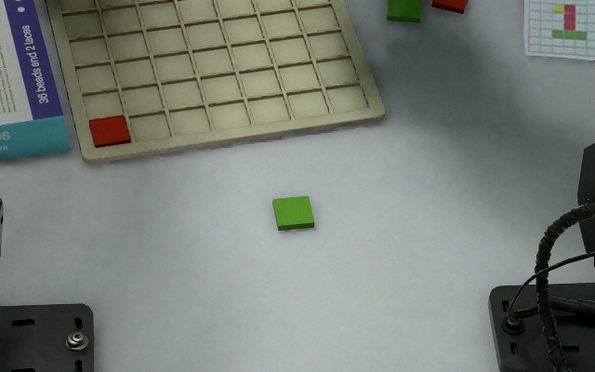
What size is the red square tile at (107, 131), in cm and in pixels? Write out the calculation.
True size ≈ 2.6 cm
Edges: (91, 134), (128, 128)
Apparent size = √((128 − 91)² + (134 − 128)²) = 37 px
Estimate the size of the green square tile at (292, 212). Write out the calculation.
True size ≈ 2.5 cm
Edges: (275, 214), (312, 211)
Apparent size = √((312 − 275)² + (214 − 211)²) = 37 px
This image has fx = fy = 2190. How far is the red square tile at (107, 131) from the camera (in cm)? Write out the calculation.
Depth = focal length × true size / apparent size = 2190 × 2.6 / 37 = 153.9 cm
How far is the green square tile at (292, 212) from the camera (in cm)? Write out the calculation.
Depth = focal length × true size / apparent size = 2190 × 2.5 / 37 = 148.0 cm
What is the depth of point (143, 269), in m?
1.460
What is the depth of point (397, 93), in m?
1.585
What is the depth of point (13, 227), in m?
1.480
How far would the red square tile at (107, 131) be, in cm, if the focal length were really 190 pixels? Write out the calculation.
Depth = focal length × true size / apparent size = 190 × 2.6 / 37 = 13.4 cm
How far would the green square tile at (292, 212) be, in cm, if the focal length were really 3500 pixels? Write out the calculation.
Depth = focal length × true size / apparent size = 3500 × 2.5 / 37 = 236.5 cm
